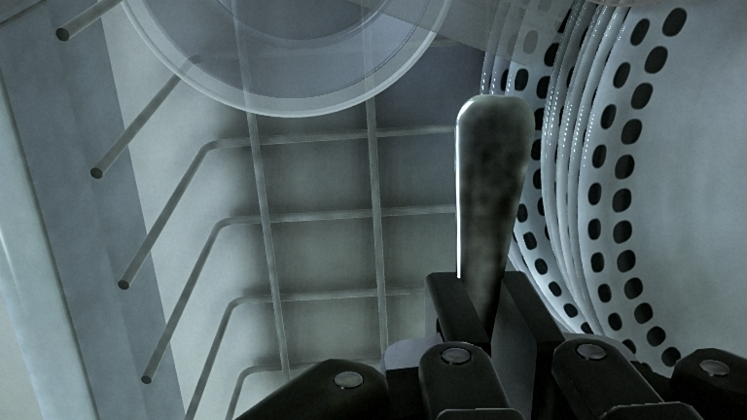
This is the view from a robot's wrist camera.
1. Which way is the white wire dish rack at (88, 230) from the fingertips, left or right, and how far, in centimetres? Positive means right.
-9.0
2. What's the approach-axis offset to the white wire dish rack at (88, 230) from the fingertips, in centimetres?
2.7
